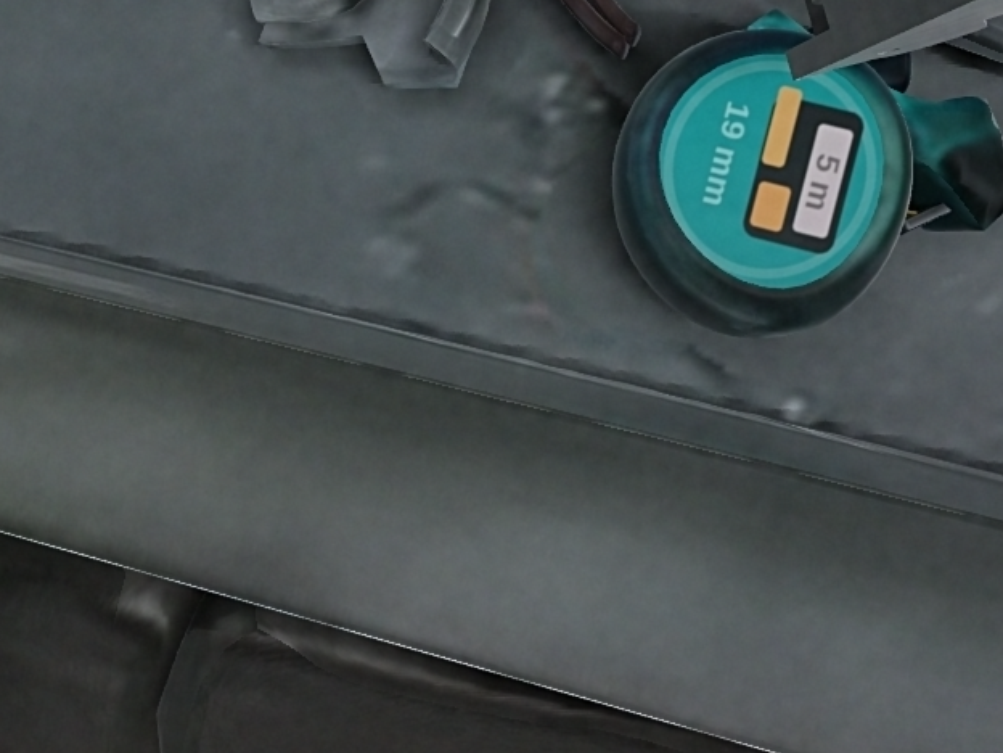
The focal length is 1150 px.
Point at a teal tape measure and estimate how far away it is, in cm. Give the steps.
Pixel: (773, 158)
Edges: (631, 258), (909, 96)
Apparent size = sqrt((909 - 631)^2 + (258 - 96)^2) = 322 px
Actual size ≈ 6.7 cm
Depth = focal length * actual size / apparent size = 1150 * 6.7 / 322 = 23.9 cm
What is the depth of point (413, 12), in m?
0.281
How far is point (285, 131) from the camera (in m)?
0.295
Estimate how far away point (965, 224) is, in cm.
25.0
